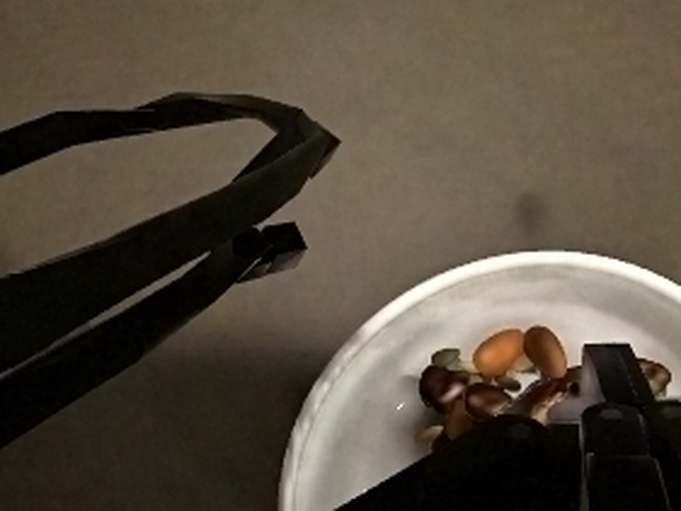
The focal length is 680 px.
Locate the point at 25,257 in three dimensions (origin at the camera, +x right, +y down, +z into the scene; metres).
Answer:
(-0.141, -0.001, 0.283)

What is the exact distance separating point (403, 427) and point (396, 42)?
0.156 metres

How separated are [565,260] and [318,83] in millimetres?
139

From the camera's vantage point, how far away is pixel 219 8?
0.946 ft

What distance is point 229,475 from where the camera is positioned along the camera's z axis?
0.259 meters

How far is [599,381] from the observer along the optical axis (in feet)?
0.449

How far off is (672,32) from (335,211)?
16.7 centimetres

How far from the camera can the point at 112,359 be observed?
4.4 cm

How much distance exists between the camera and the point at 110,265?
0.034 meters

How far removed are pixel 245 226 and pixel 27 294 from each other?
0.021 metres

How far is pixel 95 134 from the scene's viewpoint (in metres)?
0.080

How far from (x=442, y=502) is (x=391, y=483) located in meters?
0.010

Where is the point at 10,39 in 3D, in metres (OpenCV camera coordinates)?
(-0.166, -0.106, 0.301)

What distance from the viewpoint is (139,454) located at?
0.265 meters

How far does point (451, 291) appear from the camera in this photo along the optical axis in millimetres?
196

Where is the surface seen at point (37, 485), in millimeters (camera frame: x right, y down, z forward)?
(-137, 96, 269)

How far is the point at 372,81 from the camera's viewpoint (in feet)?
0.902
